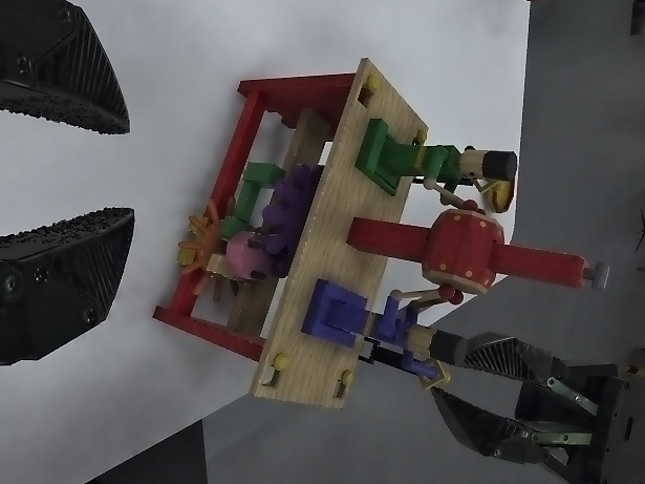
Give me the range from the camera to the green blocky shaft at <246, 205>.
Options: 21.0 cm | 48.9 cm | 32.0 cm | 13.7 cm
32.0 cm

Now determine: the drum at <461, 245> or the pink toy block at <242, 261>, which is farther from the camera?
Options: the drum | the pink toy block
the pink toy block

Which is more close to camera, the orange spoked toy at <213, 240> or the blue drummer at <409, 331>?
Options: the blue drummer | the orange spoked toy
the blue drummer

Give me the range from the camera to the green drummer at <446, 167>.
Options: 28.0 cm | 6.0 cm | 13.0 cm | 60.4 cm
28.0 cm

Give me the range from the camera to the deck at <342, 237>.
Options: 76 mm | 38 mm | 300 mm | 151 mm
300 mm

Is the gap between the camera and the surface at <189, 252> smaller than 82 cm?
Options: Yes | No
Yes

